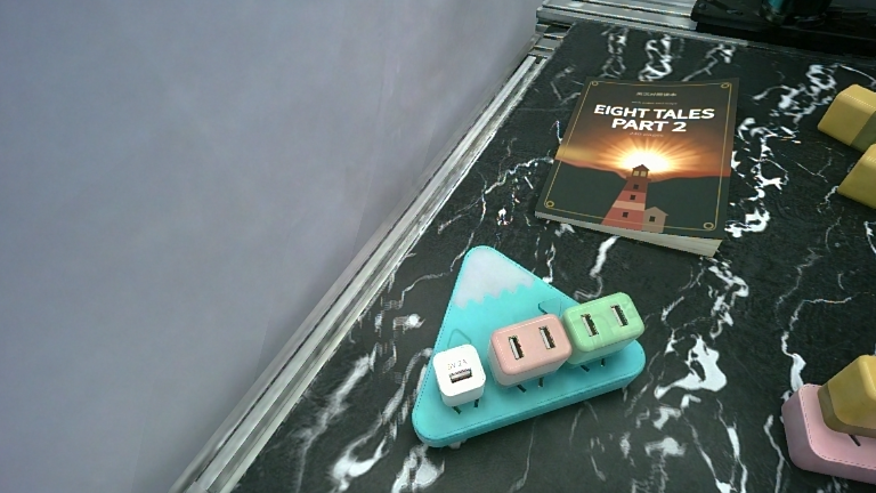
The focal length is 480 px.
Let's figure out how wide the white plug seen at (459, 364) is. Approximately 0.026 m.
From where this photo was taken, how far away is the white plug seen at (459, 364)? Roughly 0.270 m from the viewpoint.
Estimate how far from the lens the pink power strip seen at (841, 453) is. About 0.260 m from the camera.
